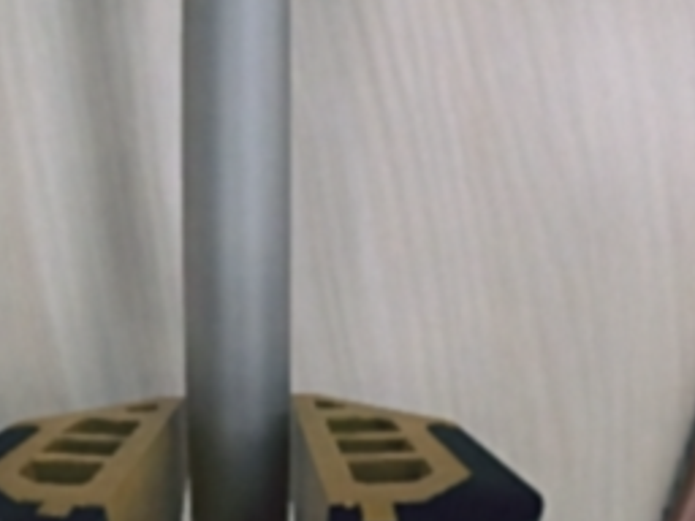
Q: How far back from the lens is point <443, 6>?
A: about 21.3 cm
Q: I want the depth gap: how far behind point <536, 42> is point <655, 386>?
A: about 3.8 cm
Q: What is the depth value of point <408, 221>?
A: about 21.5 cm
